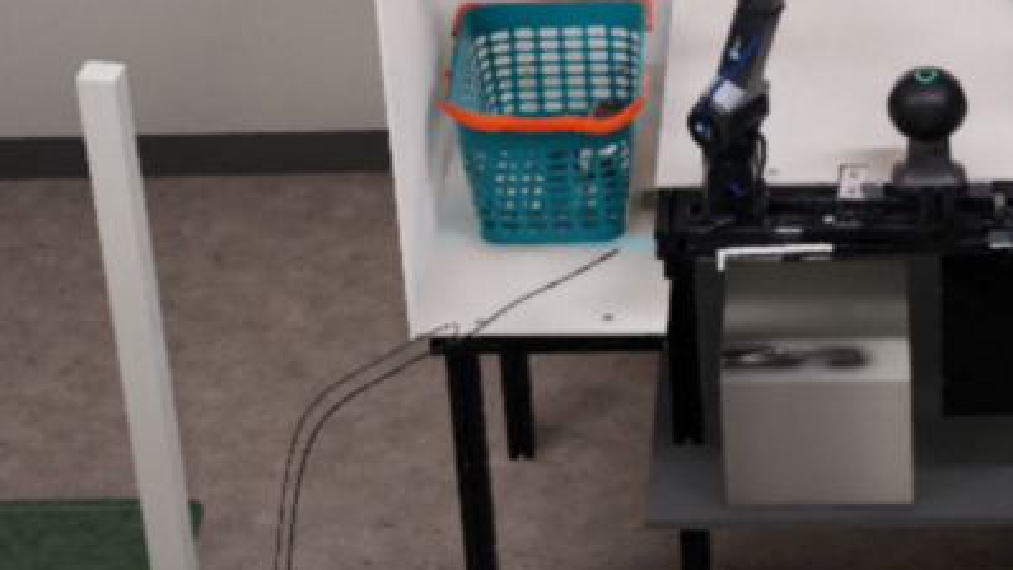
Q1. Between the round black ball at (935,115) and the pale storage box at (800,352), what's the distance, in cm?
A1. Around 38 centimetres.

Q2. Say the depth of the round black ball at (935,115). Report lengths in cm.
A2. Around 414 centimetres.

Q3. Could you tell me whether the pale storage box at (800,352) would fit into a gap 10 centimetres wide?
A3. No.

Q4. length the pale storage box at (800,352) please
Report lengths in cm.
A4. Around 34 centimetres.

